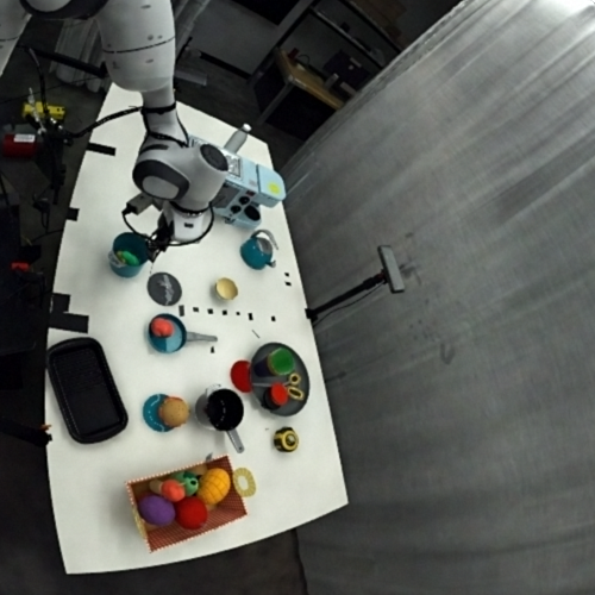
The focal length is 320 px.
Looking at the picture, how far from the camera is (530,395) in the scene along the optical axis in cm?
82.9

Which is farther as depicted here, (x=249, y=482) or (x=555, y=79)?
(x=555, y=79)

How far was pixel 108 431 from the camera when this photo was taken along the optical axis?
0.607m

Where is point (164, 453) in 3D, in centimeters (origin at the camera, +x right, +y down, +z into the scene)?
(-32.3, 40.1, 69.3)

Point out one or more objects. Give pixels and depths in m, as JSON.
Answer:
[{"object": "black baking tray", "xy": [71, 380], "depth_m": 0.612}, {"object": "teal pan", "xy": [166, 343], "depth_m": 0.826}, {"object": "purple toy fruit", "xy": [164, 514], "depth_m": 0.518}, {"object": "red toy fruit", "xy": [195, 513], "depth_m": 0.547}, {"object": "lid", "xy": [166, 292], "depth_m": 0.881}, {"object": "teal kettle", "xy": [255, 260], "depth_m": 1.138}]

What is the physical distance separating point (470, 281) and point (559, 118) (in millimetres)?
721

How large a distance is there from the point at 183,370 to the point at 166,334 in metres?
0.115

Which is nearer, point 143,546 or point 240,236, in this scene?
point 143,546

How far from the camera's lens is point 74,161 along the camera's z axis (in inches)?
61.53

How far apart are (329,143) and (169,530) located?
6.046 feet

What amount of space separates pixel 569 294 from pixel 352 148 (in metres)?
1.236

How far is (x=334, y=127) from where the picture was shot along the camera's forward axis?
1657mm

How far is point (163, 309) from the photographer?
0.865m

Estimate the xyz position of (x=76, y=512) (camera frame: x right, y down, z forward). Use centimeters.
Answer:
(-47.4, 49.7, 48.2)

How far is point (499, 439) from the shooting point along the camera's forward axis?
0.879 m

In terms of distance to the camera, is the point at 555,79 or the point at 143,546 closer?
the point at 143,546

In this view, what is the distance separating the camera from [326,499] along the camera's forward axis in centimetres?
94.0

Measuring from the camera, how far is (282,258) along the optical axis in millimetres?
1307
